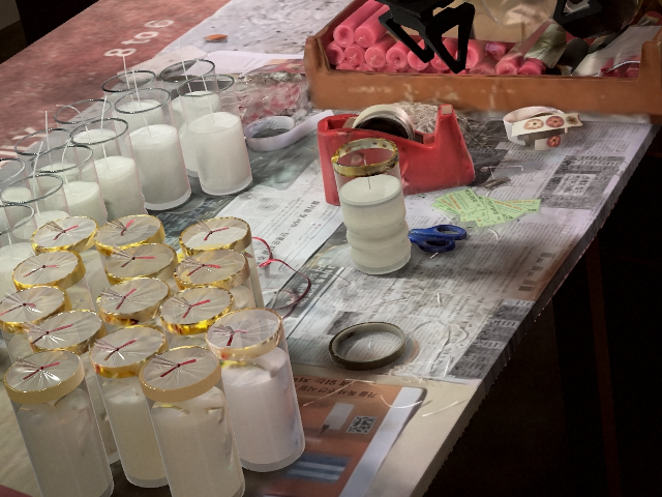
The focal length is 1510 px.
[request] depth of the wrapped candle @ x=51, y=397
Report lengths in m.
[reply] 1.46 metres
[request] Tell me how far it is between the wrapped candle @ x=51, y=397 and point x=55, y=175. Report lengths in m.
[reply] 0.51 metres
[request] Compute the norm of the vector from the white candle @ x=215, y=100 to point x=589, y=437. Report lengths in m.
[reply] 0.79 metres
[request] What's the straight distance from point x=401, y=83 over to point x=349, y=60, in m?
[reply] 0.10 metres
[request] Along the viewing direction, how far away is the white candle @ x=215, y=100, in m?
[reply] 2.07 metres
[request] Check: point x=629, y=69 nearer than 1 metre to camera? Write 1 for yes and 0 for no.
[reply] 0
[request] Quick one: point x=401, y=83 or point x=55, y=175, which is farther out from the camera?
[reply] Point x=401, y=83
